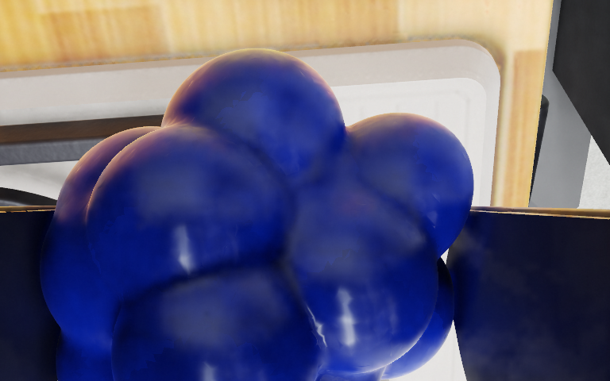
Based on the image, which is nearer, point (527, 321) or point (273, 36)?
point (527, 321)

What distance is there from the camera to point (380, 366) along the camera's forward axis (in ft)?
0.24

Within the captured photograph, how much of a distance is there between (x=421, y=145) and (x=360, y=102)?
0.396 feet

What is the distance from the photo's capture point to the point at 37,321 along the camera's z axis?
0.256ft

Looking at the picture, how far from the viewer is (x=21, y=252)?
0.241ft

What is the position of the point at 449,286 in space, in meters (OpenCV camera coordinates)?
(0.018, 0.012, 0.089)

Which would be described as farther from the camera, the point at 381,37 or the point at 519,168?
the point at 519,168

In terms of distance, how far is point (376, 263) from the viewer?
0.229 ft

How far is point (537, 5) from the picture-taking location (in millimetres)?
194

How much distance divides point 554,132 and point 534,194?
0.07m

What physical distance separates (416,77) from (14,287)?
0.461 feet

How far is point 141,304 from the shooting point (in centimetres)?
6.8

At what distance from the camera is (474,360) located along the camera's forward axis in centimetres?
8.1

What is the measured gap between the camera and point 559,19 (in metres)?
0.64

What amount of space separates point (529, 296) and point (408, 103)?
0.455 feet

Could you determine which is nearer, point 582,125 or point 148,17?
point 148,17

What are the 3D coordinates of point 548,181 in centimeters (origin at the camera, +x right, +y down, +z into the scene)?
(24.6, -0.9, 73.9)

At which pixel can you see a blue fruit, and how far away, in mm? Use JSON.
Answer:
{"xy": [276, 215], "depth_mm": 71}
